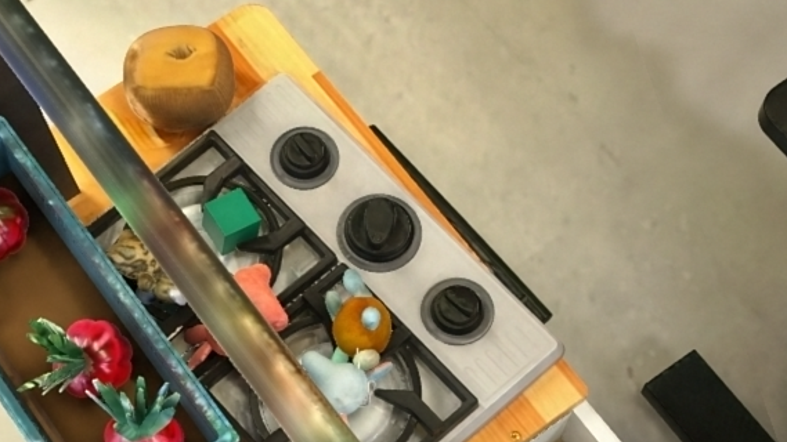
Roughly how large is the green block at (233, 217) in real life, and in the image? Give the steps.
Actual size ~ 3.9 cm
Opposite edges: (207, 234), (253, 206)
Size in pixels = sqrt((253 - 207)**2 + (234 - 206)**2) = 54 px
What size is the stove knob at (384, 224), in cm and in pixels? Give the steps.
Actual size ~ 4.7 cm
Opposite edges: (355, 254), (402, 207)
Size in pixels = sqrt((402 - 355)**2 + (254 - 207)**2) = 66 px
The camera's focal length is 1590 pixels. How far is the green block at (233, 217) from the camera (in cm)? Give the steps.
Depth = focal length * actual size / size in pixels = 1590 * 3.9 / 54 = 114.8 cm
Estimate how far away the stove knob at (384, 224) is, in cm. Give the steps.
Depth = focal length * actual size / size in pixels = 1590 * 4.7 / 66 = 113.2 cm
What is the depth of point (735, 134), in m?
1.789
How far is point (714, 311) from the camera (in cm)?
171.6
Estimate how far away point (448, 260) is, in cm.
111.7
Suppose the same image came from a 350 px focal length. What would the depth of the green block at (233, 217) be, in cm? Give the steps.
Depth = focal length * actual size / size in pixels = 350 * 3.9 / 54 = 25.3 cm
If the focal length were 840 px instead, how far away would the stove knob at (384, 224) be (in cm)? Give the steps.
Depth = focal length * actual size / size in pixels = 840 * 4.7 / 66 = 59.8 cm
